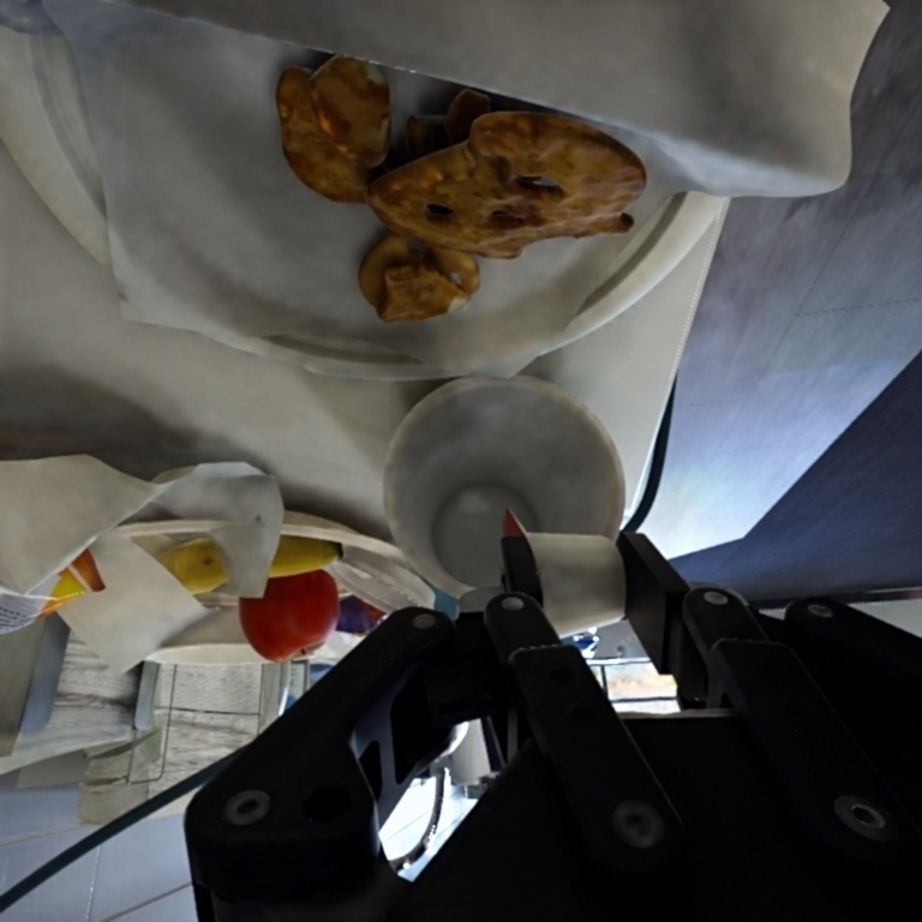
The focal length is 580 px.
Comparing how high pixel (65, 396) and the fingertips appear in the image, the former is higher.
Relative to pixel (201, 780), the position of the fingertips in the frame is higher.
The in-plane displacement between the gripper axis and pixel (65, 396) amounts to 180 millimeters to the left and 38 millimeters up.
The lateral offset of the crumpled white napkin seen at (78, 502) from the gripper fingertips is 167 millimeters to the left.
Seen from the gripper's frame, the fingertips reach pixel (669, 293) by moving 36 millimeters to the right, 76 millimeters up and 38 millimeters forward.
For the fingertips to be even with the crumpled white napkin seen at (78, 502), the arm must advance 47 millimeters.
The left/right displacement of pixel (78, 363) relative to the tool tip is 163 millimeters to the left.
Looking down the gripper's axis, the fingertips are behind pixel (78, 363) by 54 millimeters.
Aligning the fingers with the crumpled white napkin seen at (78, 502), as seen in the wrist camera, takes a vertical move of 4 millimeters up.
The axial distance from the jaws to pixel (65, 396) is 70 millimeters.
